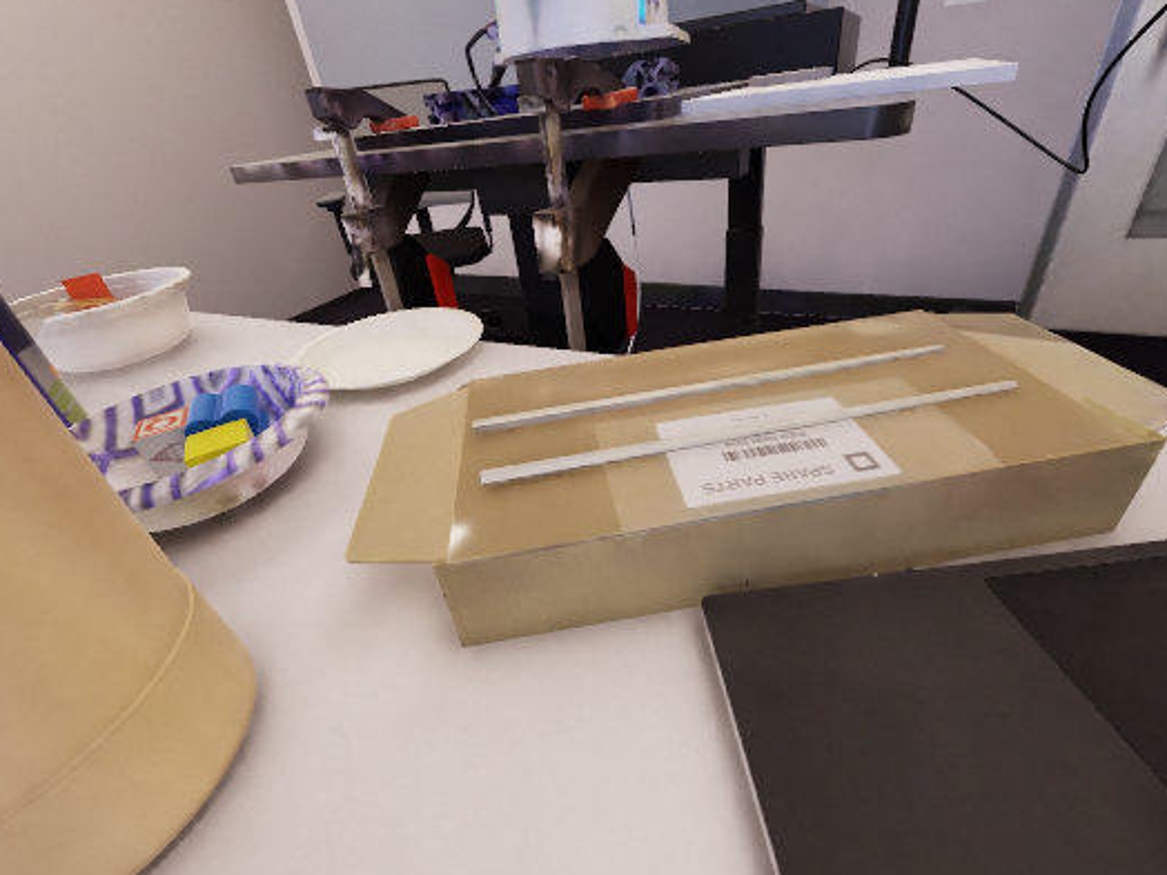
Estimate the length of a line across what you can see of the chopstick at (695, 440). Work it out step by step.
Actual size: about 21.7 cm
Endpoints: (481, 478), (1017, 384)
Apparent size = sqrt((1017 - 481)^2 + (478 - 384)^2) = 544 px
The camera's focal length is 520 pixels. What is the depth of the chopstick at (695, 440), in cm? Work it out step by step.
Distance from the camera = focal length * actual size / apparent size = 520 * 21.7 / 544 = 20.7 cm
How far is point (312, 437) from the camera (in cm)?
33.5
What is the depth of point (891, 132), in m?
0.270
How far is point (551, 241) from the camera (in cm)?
35.5
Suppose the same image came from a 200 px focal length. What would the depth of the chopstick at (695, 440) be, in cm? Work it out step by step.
Distance from the camera = focal length * actual size / apparent size = 200 * 21.7 / 544 = 8.0 cm
